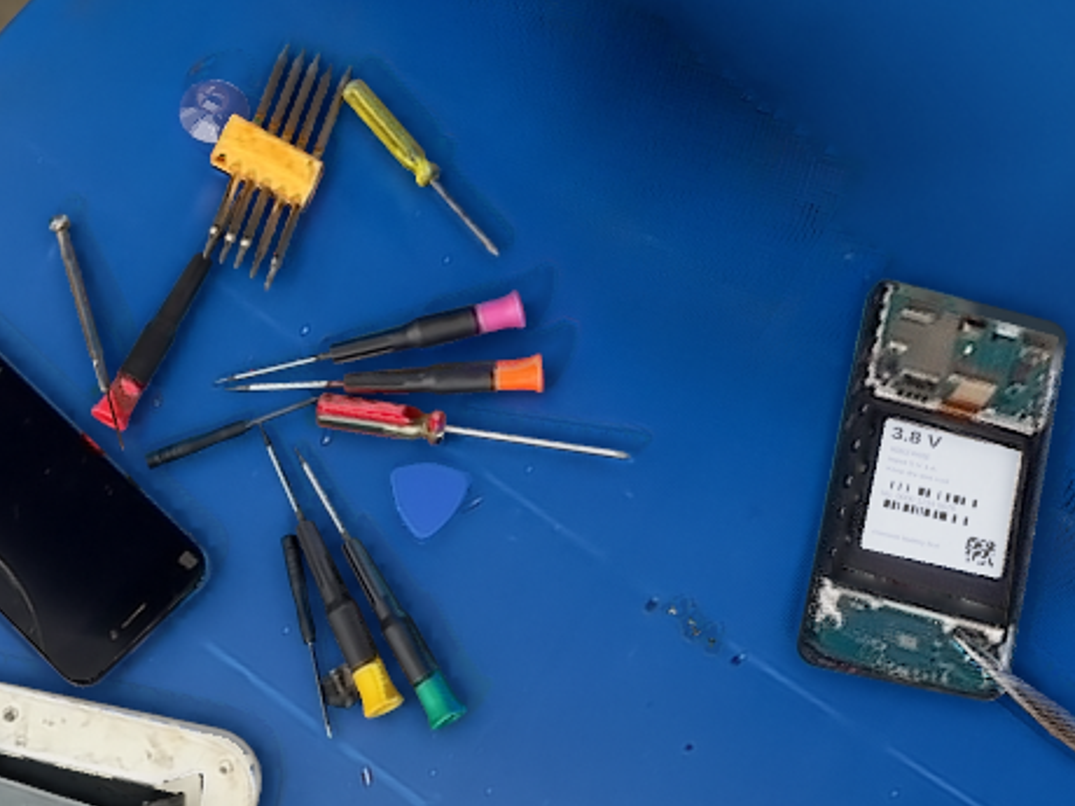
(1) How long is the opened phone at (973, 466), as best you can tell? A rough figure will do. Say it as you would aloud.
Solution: Six inches
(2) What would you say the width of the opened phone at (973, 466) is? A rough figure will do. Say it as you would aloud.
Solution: Three inches
